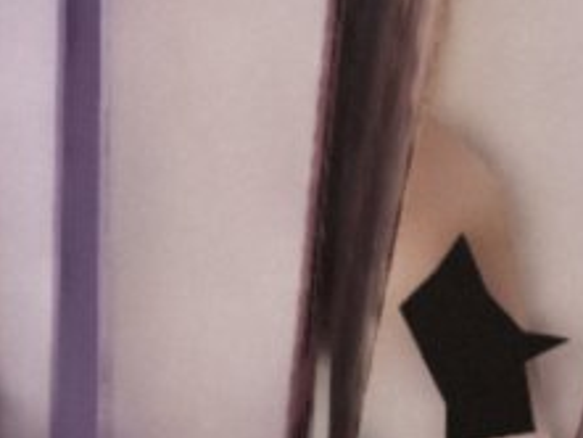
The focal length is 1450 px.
does pixel (251, 72) exceed 50 cm in distance from the camera
Answer yes or no.
Answer:
no
camera to pixel (280, 418) distance pls
[centimetres] A rough figure will do.
Answer:
31 cm
How far do you reckon pixel (489, 325) is from pixel (154, 159) (centimetres)? A rough figure will do.
Answer:
7 cm
Out of pixel (360, 225) and pixel (154, 159), which is closer in?
Answer:
pixel (154, 159)
What is the distance between pixel (573, 397) and pixel (251, 72), measured point to point (centimetres)? A rough figure will do.
Answer:
10 cm
please estimate depth for pixel (489, 325)
[centimetres] A rough figure will do.
Answer:
29 cm
